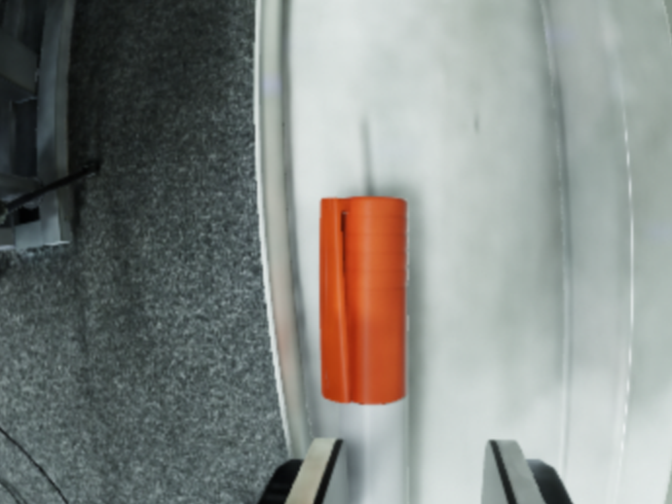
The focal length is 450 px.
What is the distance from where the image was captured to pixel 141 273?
0.735 meters

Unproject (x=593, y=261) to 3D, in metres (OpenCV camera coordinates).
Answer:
(0.062, 0.002, 0.098)

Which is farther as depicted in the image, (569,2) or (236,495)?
(236,495)

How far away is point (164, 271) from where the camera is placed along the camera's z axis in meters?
0.739

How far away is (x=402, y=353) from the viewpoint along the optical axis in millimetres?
92

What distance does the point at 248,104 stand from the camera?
740mm

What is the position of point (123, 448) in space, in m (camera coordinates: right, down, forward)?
(-0.415, 0.355, 0.742)

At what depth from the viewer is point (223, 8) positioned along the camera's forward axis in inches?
28.54

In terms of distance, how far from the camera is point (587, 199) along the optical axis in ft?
0.322

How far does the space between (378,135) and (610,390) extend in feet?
0.274

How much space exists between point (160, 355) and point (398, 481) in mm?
738

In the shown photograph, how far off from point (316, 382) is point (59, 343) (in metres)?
0.812

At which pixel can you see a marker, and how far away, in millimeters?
(367, 466), 90 millimeters

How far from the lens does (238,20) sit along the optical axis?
729mm

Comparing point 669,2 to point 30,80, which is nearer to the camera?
point 669,2

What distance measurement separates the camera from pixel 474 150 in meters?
0.107

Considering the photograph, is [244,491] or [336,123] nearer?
[336,123]

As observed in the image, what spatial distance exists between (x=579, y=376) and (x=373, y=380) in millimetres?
59
